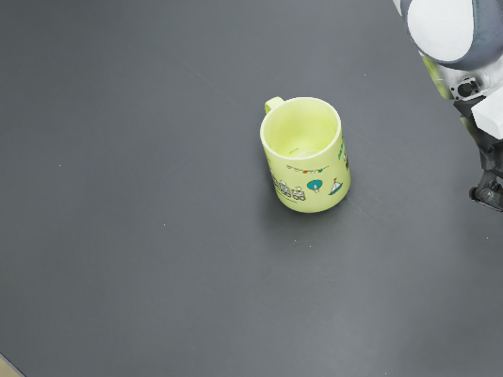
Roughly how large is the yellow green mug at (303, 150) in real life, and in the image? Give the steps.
Real span ≈ 12.5 cm
Edges: (294, 98), (315, 211)
Span in pixels = sqrt((315 - 294)^2 + (211 - 98)^2) = 115 px
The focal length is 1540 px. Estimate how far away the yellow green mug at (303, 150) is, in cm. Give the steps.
Depth = focal length * real span / span in pixels = 1540 * 12.5 / 115 = 167.4 cm
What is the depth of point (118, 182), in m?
1.731
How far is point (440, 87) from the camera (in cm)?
141.4
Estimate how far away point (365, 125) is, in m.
1.724
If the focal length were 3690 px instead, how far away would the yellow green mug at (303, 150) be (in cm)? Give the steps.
Depth = focal length * real span / span in pixels = 3690 * 12.5 / 115 = 401.1 cm
